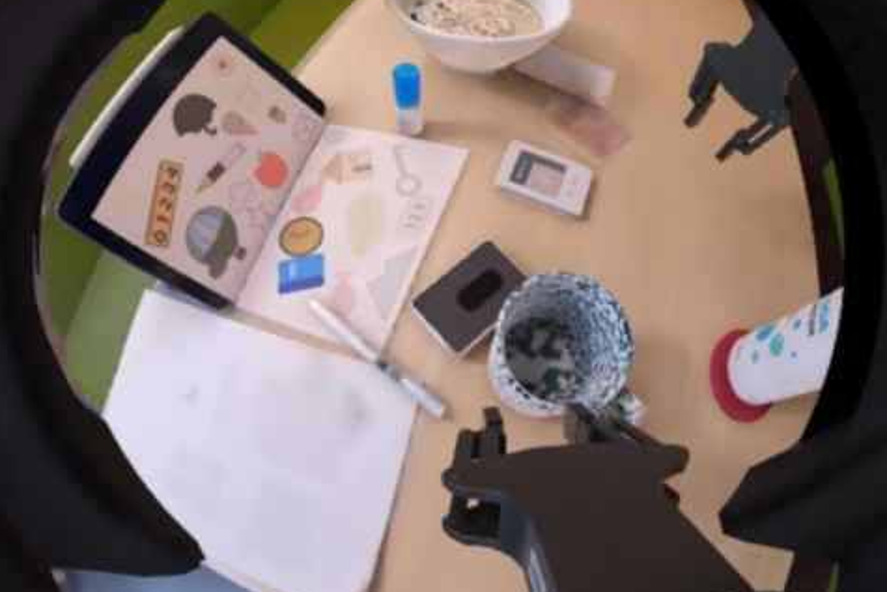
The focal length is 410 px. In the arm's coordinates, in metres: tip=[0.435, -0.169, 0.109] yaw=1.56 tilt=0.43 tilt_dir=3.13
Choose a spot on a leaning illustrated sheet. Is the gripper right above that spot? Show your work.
Leaning illustrated sheet: pixel (241, 126)
Spot straight below the gripper: (498, 429)
Offset right in the image: about -0.234 m
Offset up in the image: about 0.261 m
Image right, in the arm's axes = (cos(yaw), sin(yaw)) = (cos(1.56), sin(1.56)) = (0.011, 1.000)
Image up, in the arm's axes = (-sin(yaw), cos(yaw)) = (-1.000, 0.011)
Move = offset right * image right + offset up * image up = -0.234 * (0.011, 1.000) + 0.261 * (-1.000, 0.011) = (-0.264, -0.231) m
Goal = tip + move = (0.435, -0.169) + (-0.264, -0.231) = (0.171, -0.400) m
Distance to move = sqrt((-0.264)^2 + (-0.231)^2) = 0.351 m
Lined up (within 0.02 m)? 0.351 >= 0.02, so no
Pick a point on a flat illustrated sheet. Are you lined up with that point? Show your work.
Flat illustrated sheet: pixel (368, 256)
Spot straight below the gripper: (498, 429)
Offset right in the image: about -0.107 m
Offset up in the image: about 0.147 m
Image right, in the arm's axes = (cos(yaw), sin(yaw)) = (cos(1.56), sin(1.56)) = (0.011, 1.000)
Image up, in the arm's axes = (-sin(yaw), cos(yaw)) = (-1.000, 0.011)
Move = offset right * image right + offset up * image up = -0.107 * (0.011, 1.000) + 0.147 * (-1.000, 0.011) = (-0.148, -0.105) m
Goal = tip + move = (0.435, -0.169) + (-0.148, -0.105) = (0.287, -0.274) m
Distance to move = sqrt((-0.148)^2 + (-0.105)^2) = 0.181 m
Lined up (within 0.02 m)? 0.181 >= 0.02, so no
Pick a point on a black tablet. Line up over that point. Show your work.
Black tablet: pixel (139, 114)
Spot straight below the gripper: (498, 429)
Offset right in the image: about -0.303 m
Offset up in the image: about 0.229 m
Image right, in the arm's axes = (cos(yaw), sin(yaw)) = (cos(1.56), sin(1.56)) = (0.011, 1.000)
Image up, in the arm's axes = (-sin(yaw), cos(yaw)) = (-1.000, 0.011)
Move = offset right * image right + offset up * image up = -0.303 * (0.011, 1.000) + 0.229 * (-1.000, 0.011) = (-0.232, -0.300) m
Goal = tip + move = (0.435, -0.169) + (-0.232, -0.300) = (0.203, -0.469) m
Distance to move = sqrt((-0.232)^2 + (-0.300)^2) = 0.379 m
Lined up already (within 0.02 m)? 0.379 >= 0.02, so no
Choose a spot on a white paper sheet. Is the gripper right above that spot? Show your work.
White paper sheet: pixel (281, 462)
Spot straight below the gripper: (498, 429)
Offset right in the image: about -0.173 m
Offset up in the image: about -0.031 m
Image right, in the arm's axes = (cos(yaw), sin(yaw)) = (cos(1.56), sin(1.56)) = (0.011, 1.000)
Image up, in the arm's axes = (-sin(yaw), cos(yaw)) = (-1.000, 0.011)
Move = offset right * image right + offset up * image up = -0.173 * (0.011, 1.000) + (-0.031) * (-1.000, 0.011) = (0.029, -0.173) m
Goal = tip + move = (0.435, -0.169) + (0.029, -0.173) = (0.464, -0.342) m
Distance to move = sqrt(0.029^2 + (-0.173)^2) = 0.175 m
Lined up (within 0.02 m)? 0.175 >= 0.02, so no
